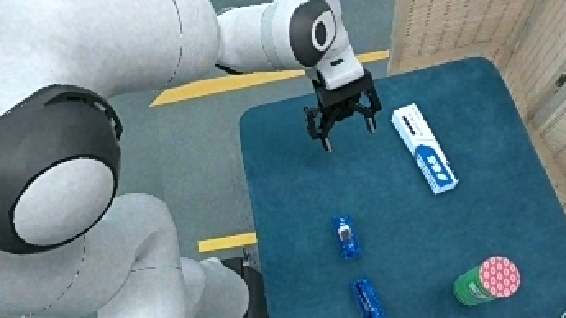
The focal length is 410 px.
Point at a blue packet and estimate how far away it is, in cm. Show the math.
Location: (353, 245)
Endpoints: (339, 216), (352, 257)
Size in the image = √((352 − 339)² + (257 − 216)²) = 43 px
Actual size ≈ 9.4 cm
Depth = focal length × actual size / size in the image = 410 × 9.4 / 43 = 89.6 cm
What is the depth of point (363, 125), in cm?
105.0
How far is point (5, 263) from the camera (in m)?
0.322
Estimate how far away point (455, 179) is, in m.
0.936
